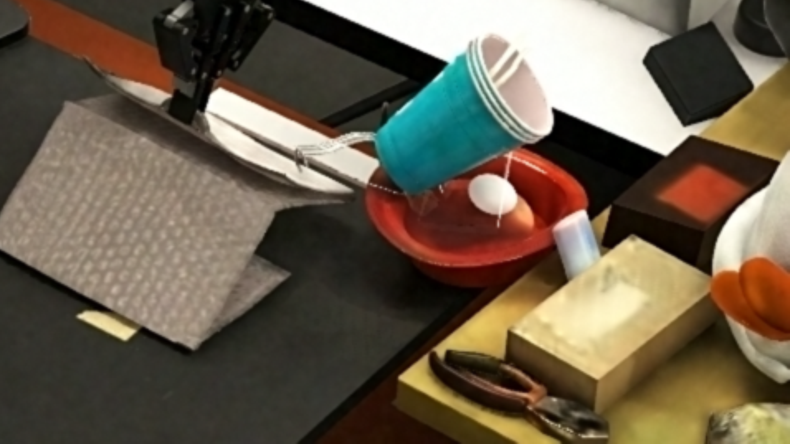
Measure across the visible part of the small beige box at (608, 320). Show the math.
True size: about 9.5 cm
Edges: (574, 277), (651, 372)
Size in pixels = sqrt((651 - 574)^2 + (372 - 277)^2) = 122 px
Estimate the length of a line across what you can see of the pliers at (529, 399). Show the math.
True size: about 15.9 cm
Edges: (428, 354), (609, 435)
Size in pixels = sqrt((609 - 428)^2 + (435 - 354)^2) = 198 px
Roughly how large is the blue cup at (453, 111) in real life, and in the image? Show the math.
True size: about 14.1 cm
Edges: (375, 146), (537, 75)
Size in pixels = sqrt((537 - 375)^2 + (146 - 75)^2) = 177 px
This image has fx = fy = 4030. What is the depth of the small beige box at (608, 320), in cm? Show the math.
Distance = focal length * true size / size in pixels = 4030 * 9.5 / 122 = 313.8 cm
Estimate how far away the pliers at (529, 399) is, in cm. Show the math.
Distance = focal length * true size / size in pixels = 4030 * 15.9 / 198 = 323.6 cm
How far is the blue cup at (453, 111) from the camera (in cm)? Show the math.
Distance = focal length * true size / size in pixels = 4030 * 14.1 / 177 = 321.0 cm
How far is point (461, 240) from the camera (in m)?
3.20
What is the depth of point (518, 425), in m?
3.04
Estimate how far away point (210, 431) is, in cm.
305.8
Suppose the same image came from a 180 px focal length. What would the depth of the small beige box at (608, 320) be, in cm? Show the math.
Distance = focal length * true size / size in pixels = 180 * 9.5 / 122 = 14.0 cm
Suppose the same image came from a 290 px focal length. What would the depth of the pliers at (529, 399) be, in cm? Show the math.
Distance = focal length * true size / size in pixels = 290 * 15.9 / 198 = 23.3 cm
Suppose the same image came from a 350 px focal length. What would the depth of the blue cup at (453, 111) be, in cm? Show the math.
Distance = focal length * true size / size in pixels = 350 * 14.1 / 177 = 27.9 cm
